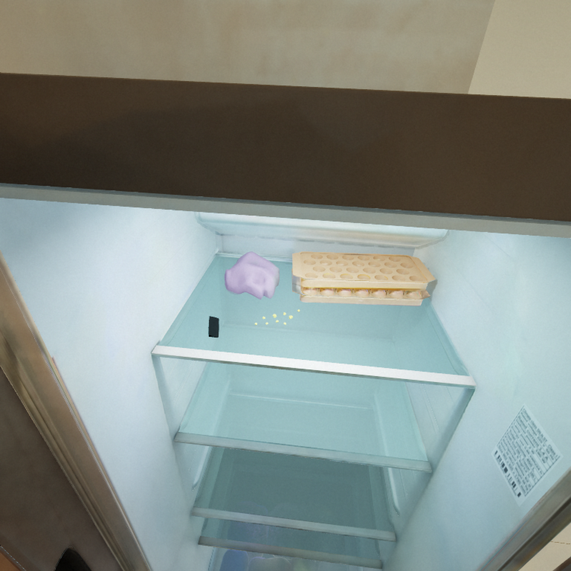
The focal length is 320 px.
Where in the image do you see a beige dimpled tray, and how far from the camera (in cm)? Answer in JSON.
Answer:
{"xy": [364, 268], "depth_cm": 59.3}

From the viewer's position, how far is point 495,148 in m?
0.16

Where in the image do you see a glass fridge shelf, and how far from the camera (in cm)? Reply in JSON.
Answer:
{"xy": [328, 330], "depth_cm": 50.8}

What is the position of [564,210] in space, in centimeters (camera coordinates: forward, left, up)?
(17.2, -15.1, 4.1)

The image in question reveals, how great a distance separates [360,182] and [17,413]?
33.4cm

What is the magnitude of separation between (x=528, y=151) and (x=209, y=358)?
401mm

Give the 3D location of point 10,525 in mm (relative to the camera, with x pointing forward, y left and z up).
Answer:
(277, 240, -209)

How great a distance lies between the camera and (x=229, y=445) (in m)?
0.55

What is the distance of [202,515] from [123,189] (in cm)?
76.1

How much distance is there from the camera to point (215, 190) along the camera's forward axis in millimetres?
184

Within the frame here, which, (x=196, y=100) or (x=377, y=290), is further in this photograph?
(x=377, y=290)

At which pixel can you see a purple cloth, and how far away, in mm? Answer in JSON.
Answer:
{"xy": [242, 276], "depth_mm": 572}

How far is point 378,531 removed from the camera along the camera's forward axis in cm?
68.3

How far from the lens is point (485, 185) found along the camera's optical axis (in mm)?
169

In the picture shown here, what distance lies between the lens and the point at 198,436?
1.852ft

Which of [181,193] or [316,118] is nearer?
[316,118]

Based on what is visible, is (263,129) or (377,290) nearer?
(263,129)

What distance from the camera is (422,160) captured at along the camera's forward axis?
0.544 feet

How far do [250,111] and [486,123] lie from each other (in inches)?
4.58

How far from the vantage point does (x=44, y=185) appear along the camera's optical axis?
0.19 meters

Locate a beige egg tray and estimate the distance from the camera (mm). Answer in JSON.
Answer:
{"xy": [296, 285], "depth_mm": 591}
